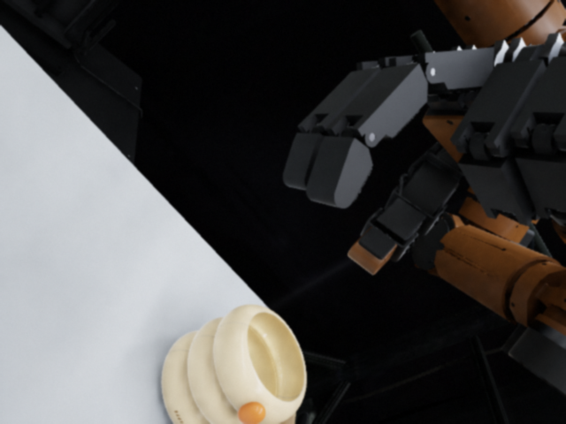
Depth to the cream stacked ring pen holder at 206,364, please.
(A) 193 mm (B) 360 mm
B
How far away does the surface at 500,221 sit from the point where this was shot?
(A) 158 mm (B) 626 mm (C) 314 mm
B
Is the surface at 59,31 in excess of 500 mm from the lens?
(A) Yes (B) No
A
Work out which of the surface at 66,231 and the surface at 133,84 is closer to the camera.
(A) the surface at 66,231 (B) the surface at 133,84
A
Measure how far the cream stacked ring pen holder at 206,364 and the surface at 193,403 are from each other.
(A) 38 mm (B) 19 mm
A
